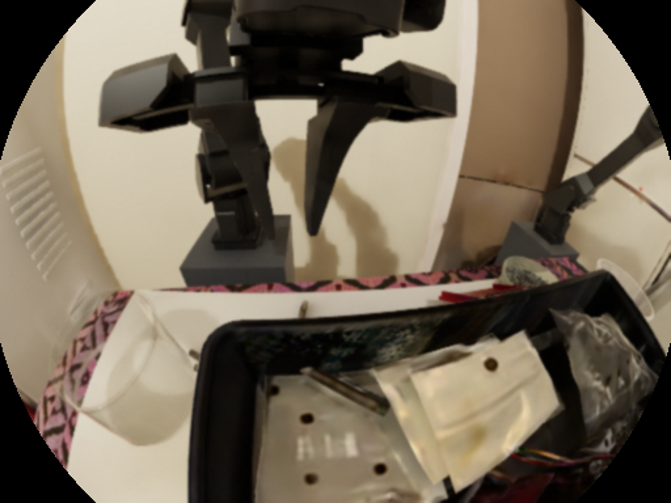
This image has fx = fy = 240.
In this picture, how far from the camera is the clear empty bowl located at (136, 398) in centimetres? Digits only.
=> 7.2
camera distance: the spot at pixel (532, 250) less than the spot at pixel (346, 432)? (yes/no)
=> No.
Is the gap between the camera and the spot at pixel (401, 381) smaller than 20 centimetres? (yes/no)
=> Yes.
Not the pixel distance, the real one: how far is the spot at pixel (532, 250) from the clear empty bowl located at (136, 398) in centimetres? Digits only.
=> 59.9
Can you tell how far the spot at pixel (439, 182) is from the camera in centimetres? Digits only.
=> 78.6
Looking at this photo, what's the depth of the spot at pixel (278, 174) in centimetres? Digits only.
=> 72.9
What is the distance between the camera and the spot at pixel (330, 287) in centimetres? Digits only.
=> 23.4
